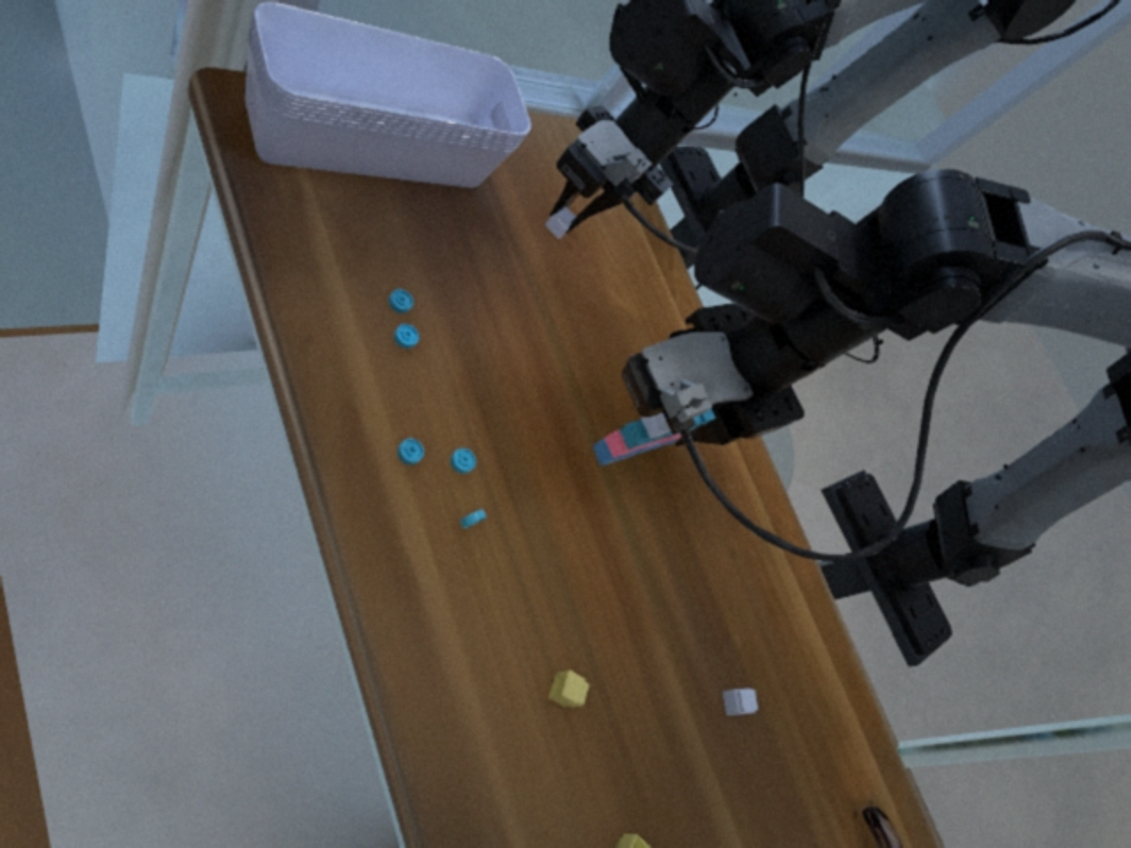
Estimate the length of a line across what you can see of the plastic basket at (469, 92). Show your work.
Physical size: about 22.6 cm
Opposite edges: (261, 44), (526, 109)
Size in pixels = sqrt((526 - 261)^2 + (109 - 44)^2) = 273 px
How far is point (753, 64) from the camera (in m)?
0.608
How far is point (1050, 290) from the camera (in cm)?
42.1
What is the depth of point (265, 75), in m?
0.543
